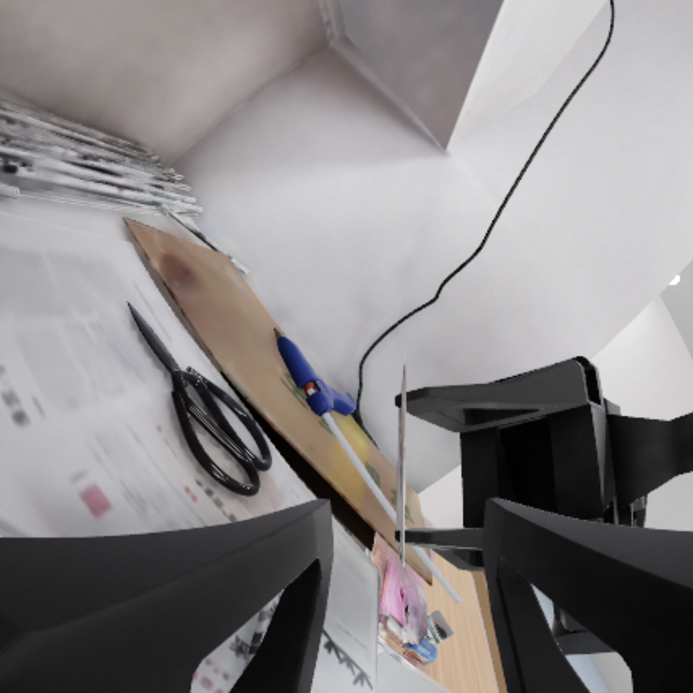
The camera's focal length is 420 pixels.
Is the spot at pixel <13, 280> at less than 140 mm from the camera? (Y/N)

N

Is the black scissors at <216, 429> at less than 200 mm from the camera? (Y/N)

N

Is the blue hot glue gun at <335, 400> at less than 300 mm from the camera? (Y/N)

N

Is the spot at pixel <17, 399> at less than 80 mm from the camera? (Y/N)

N

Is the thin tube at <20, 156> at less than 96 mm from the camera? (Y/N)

N

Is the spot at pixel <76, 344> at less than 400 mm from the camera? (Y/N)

Y

